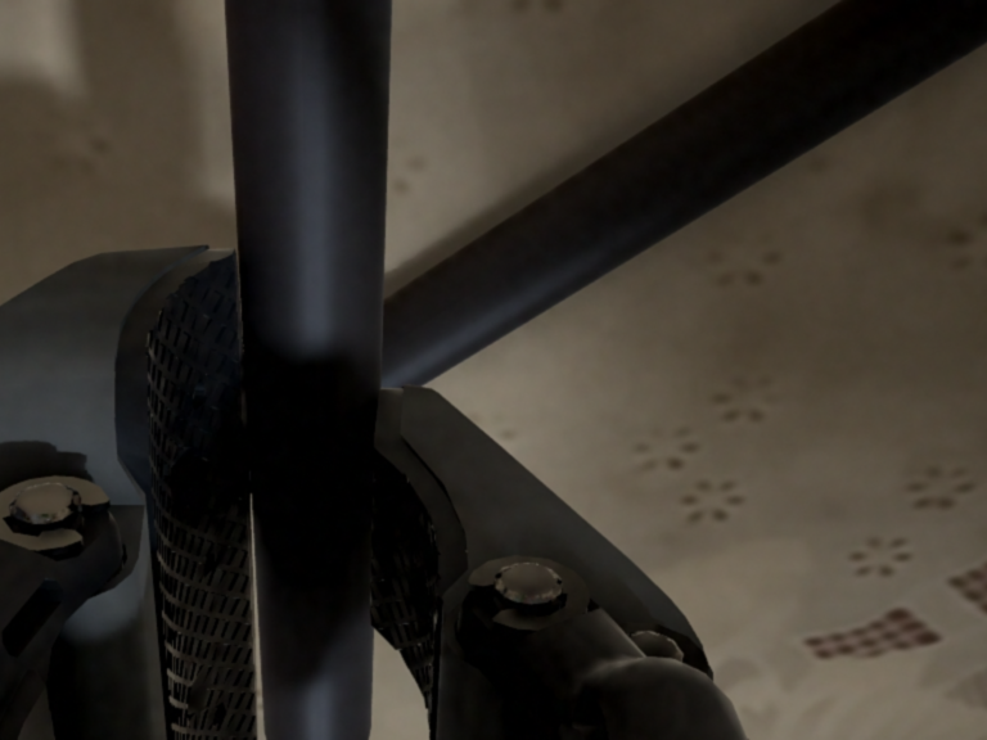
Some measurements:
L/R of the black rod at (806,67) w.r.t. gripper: right
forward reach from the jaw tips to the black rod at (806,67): 0.036 m
